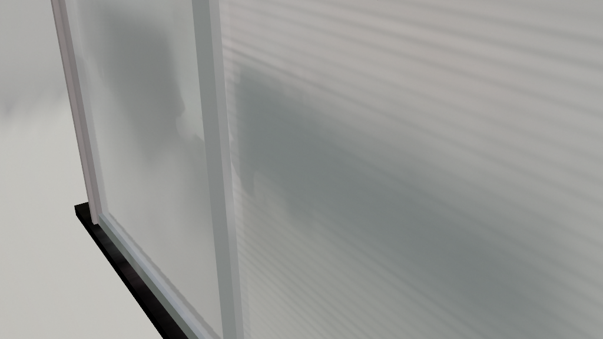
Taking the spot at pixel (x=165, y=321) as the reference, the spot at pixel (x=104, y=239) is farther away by 0.48 metres.
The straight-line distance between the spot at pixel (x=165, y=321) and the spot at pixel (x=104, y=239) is 0.64 metres.
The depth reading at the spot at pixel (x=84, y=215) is 2.79 metres.
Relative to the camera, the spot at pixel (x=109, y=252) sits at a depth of 2.51 metres.
